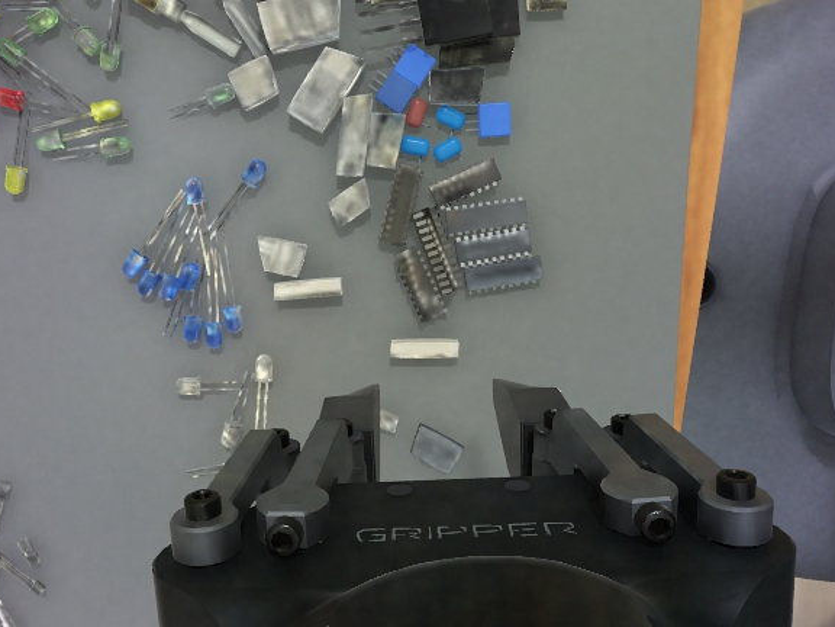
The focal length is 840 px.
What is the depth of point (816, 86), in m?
0.711
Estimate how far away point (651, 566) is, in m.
0.114
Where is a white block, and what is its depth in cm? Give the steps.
Position in the image: (421, 346)
Edges: (389, 348), (458, 348)
Apparent span = 458 − 389 = 69 px
Actual span ≈ 2.2 cm
Depth = focal length × actual span / apparent span = 840 × 2.2 / 69 = 26.8 cm
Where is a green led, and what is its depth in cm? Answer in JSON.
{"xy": [90, 48], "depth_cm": 25.9}
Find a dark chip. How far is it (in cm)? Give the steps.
Position in the image: (467, 186)
Edges: (433, 197), (497, 168)
Apparent span = √((497 − 433)² + (197 − 168)²) = 70 px
Actual span ≈ 2.2 cm
Depth = focal length × actual span / apparent span = 840 × 2.2 / 70 = 26.4 cm
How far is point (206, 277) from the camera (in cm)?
27.4
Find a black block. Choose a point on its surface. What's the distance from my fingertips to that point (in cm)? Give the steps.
Where the fingertips would meet: pixel (435, 387), depth ≈ 23.8 cm
Black block: pixel (455, 26), depth ≈ 25.2 cm
Forward = object depth − fingertip depth = 25.2 − 23.8 = 1.4 cm
Right of the fingertips ≈ 0.7 cm
Down from the fingertips ≈ -10.7 cm
Straight-line distance = √(forward² + right² + down²) = √(1.4² + 0.7² + (-10.7)²) = 10.8 cm
